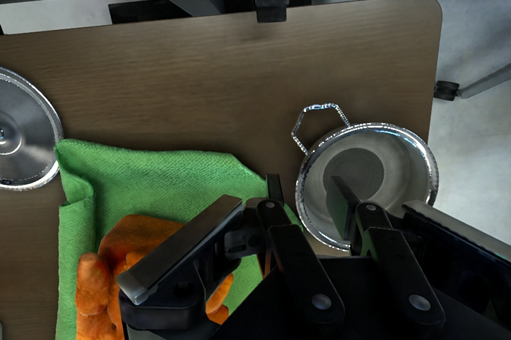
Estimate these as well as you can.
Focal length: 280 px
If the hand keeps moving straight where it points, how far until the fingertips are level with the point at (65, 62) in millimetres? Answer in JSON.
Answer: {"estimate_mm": 52}
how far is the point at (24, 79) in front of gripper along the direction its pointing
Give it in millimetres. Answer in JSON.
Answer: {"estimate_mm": 49}
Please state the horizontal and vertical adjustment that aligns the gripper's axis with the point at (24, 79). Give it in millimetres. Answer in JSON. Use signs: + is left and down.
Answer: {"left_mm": 192, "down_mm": -62}
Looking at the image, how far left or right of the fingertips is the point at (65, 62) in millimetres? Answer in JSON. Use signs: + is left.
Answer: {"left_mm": 162}
